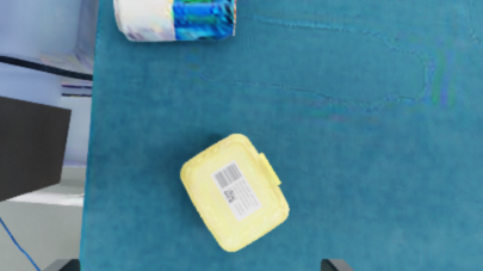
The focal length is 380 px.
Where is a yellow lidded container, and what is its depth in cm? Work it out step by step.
Position in the image: (253, 199)
Edges: (209, 147), (262, 235)
Span in pixels = √((262 − 209)² + (235 − 147)²) = 103 px
Real span ≈ 8.8 cm
Depth = focal length × real span / span in pixels = 380 × 8.8 / 103 = 32.5 cm
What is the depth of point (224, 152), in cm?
33.7
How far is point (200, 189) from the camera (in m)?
0.33
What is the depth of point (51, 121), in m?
0.65
